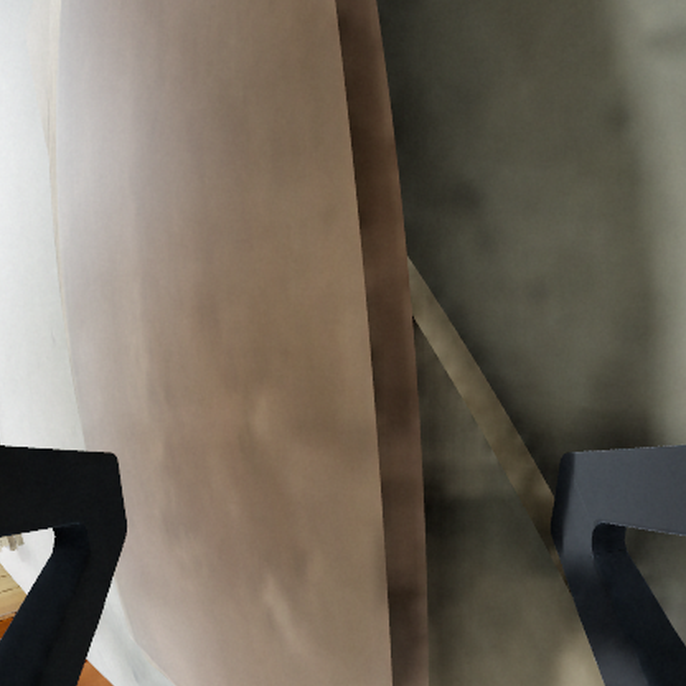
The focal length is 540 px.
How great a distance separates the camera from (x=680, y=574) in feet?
0.240

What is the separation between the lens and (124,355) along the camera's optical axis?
0.143m

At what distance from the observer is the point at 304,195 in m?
0.084

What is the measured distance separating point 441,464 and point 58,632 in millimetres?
69

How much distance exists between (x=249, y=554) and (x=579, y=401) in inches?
2.85

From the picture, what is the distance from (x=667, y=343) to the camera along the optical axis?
0.075 meters

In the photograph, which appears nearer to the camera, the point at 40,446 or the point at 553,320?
the point at 553,320

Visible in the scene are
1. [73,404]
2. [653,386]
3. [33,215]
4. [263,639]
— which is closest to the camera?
[653,386]

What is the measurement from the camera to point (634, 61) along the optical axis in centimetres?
7.2

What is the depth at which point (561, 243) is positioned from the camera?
86 millimetres

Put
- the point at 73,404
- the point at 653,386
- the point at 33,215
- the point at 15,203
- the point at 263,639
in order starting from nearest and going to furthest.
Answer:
the point at 653,386, the point at 263,639, the point at 73,404, the point at 33,215, the point at 15,203

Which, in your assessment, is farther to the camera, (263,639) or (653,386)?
(263,639)

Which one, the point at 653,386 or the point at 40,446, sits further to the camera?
the point at 40,446

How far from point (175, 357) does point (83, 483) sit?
0.056 metres

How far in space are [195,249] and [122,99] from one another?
0.062 metres

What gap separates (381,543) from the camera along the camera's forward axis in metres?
0.079

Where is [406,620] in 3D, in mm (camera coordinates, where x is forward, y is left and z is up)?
(83, -11, -46)

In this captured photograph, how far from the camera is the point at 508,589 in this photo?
8.6cm

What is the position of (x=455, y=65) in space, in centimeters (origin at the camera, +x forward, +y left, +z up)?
(9.6, -2.2, 5.5)

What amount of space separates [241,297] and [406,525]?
0.163ft

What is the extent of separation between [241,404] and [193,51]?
0.252ft

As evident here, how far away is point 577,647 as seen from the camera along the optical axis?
7.6 centimetres

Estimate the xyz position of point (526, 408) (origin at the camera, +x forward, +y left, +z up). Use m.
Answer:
(0.094, -0.033, -0.011)
